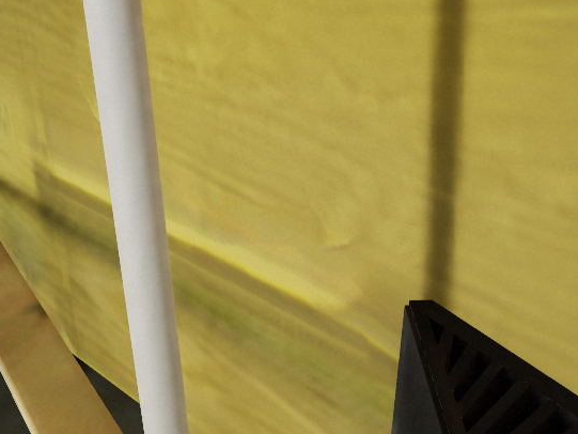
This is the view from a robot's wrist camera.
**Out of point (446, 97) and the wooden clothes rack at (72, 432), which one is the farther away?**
The wooden clothes rack at (72, 432)

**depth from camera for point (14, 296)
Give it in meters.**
0.402 meters

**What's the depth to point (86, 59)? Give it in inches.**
16.1 inches

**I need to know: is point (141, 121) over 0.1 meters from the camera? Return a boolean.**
True

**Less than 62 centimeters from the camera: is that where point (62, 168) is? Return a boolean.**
True

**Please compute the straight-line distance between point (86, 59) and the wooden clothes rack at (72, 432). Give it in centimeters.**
18.2 centimeters

